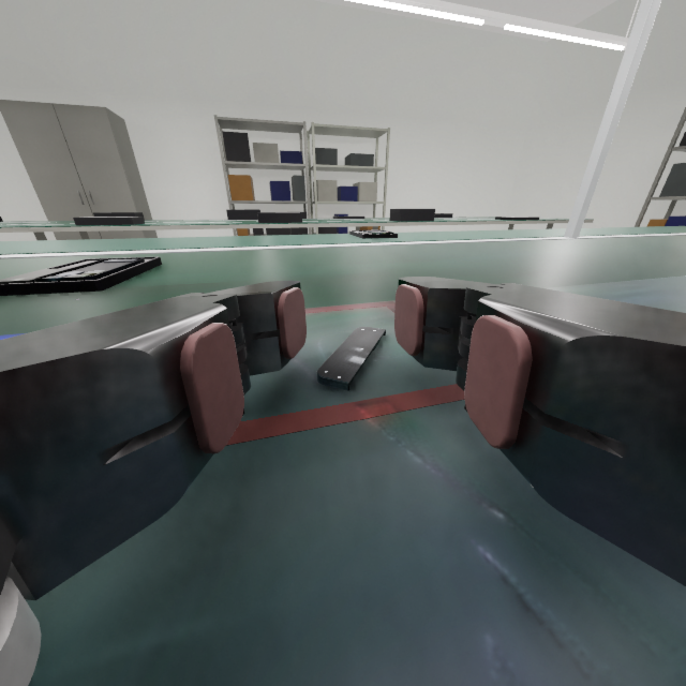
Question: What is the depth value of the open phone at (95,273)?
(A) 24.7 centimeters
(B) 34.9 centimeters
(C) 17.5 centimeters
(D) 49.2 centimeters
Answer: (B) 34.9 centimeters

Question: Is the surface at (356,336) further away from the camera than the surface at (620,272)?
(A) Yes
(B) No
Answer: (B) No

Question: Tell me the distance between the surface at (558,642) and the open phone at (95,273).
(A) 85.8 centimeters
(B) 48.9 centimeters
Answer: (B) 48.9 centimeters

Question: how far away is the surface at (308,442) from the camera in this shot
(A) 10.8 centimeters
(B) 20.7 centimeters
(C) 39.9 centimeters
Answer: (A) 10.8 centimeters

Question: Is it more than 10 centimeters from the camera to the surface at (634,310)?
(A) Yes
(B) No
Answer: (B) No

